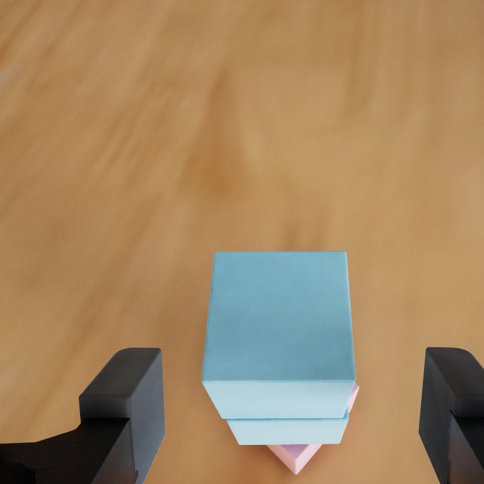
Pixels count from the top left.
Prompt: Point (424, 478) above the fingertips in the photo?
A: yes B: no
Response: B: no

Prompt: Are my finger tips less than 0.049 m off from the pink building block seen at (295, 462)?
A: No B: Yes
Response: A: No

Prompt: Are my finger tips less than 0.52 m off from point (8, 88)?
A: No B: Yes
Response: B: Yes

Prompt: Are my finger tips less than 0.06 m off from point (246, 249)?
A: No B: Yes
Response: A: No

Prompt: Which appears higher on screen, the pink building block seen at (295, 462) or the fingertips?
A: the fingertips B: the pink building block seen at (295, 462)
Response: A: the fingertips

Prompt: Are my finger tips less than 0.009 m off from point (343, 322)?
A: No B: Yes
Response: A: No

